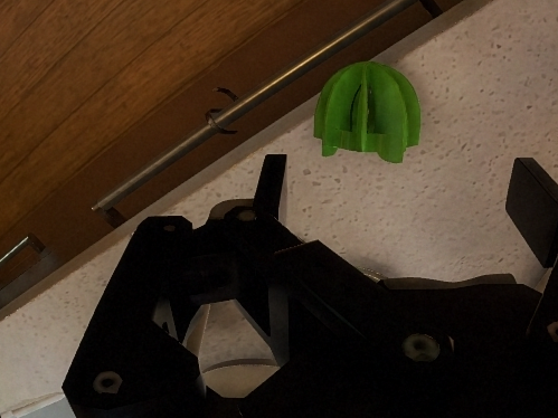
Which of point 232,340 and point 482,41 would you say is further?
point 232,340

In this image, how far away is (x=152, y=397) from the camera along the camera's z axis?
0.07 metres

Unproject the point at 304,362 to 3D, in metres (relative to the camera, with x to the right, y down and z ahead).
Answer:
(0.004, 0.027, 0.083)

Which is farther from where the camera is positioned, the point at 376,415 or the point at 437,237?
the point at 437,237

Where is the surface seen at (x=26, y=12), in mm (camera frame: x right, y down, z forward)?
(-716, -509, 1138)

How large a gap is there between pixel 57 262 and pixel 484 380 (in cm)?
54.7

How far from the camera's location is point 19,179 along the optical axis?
1.42 meters

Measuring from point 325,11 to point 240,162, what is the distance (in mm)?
487

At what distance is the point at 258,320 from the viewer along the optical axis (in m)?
0.12

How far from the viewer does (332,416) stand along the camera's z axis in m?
0.07

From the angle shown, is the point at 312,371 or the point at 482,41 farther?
the point at 482,41

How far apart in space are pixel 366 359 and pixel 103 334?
4.6 cm

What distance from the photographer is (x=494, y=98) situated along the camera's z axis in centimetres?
27.2

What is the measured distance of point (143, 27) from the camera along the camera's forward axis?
114.5 centimetres

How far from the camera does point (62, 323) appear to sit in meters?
0.40

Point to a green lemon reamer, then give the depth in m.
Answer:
(386, 129), 0.241 m

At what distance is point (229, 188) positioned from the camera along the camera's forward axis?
0.32 m

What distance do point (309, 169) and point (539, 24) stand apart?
171 mm
